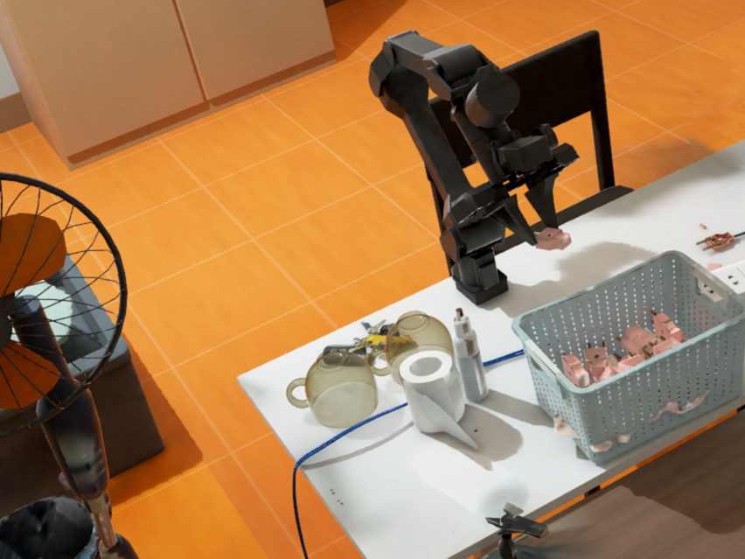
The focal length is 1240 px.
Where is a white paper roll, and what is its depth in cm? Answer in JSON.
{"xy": [445, 395], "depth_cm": 163.8}
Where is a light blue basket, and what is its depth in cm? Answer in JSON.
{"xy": [720, 335], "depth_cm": 155.1}
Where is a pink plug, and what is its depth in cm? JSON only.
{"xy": [546, 239], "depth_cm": 162.0}
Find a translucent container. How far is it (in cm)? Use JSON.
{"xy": [336, 387], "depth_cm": 168.6}
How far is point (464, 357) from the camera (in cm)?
166.5
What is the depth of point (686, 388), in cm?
157.4
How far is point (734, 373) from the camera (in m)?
1.601
